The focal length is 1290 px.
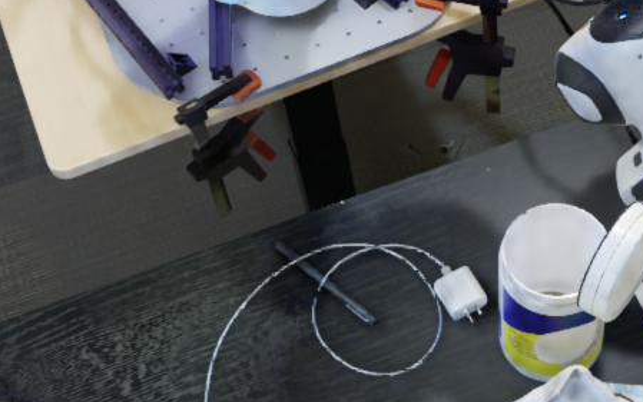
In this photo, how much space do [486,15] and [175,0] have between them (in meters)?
0.386

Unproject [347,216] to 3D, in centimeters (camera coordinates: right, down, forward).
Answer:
(2.9, 1.8, 146.9)

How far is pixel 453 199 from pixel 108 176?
1103mm

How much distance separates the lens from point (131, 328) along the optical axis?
4.688 feet

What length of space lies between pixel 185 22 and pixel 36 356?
1.481 ft

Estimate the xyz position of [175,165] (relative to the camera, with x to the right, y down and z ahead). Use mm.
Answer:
(-272, -67, 2415)

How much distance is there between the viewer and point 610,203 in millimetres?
1436

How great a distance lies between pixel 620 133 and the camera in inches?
58.33

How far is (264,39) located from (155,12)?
14.7cm

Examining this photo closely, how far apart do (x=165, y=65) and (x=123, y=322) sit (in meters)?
0.314

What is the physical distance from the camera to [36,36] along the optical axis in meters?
1.622

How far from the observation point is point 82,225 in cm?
237.2

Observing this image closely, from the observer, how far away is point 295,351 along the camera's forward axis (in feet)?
4.561

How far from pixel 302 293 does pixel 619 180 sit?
0.376 m

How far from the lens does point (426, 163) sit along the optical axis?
2350mm

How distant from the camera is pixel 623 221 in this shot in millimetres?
1096

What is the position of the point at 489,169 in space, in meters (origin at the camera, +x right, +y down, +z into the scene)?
(0.193, -0.036, 1.477)

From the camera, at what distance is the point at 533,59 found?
8.010 feet
